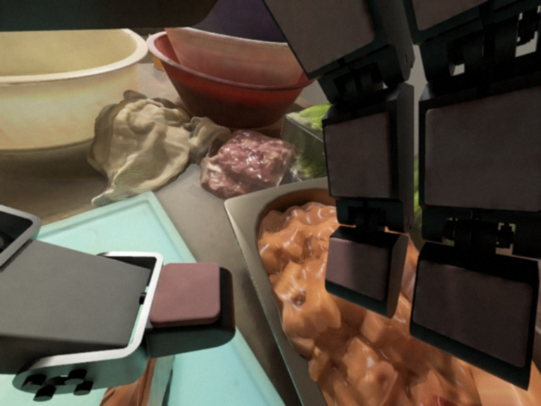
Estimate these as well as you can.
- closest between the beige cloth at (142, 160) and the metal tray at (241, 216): The metal tray.
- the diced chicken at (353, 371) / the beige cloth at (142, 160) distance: 30.6 centimetres.
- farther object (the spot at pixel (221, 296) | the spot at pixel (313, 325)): The spot at pixel (313, 325).
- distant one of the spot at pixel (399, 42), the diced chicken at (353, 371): The diced chicken at (353, 371).
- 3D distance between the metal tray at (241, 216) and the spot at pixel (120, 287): 13.9 centimetres.
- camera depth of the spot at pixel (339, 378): 13.3 centimetres.
